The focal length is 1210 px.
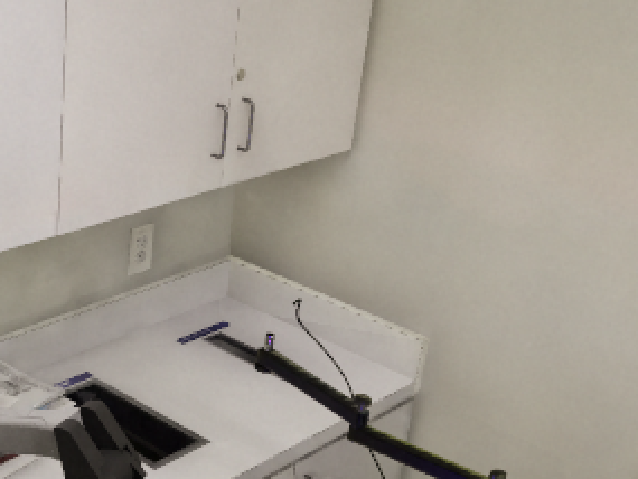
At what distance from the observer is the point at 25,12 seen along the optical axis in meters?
1.917

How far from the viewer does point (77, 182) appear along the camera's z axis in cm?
212.8

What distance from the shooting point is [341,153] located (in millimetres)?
2845

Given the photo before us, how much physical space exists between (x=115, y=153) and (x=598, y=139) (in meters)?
0.941

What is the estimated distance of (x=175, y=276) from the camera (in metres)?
2.957

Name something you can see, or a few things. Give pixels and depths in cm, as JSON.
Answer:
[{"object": "cabinet door", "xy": [126, 108], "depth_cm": 217.3}]

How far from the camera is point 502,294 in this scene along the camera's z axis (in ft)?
8.768

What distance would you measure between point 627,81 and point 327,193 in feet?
2.465

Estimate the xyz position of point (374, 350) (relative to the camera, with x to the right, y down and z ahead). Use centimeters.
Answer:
(12.7, 26.0, 288.0)

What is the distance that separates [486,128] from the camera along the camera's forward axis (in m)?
2.609

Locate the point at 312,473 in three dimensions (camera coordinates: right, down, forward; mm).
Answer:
(-14, 498, 2580)

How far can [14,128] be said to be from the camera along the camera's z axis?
1971mm

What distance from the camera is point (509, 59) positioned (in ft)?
8.353
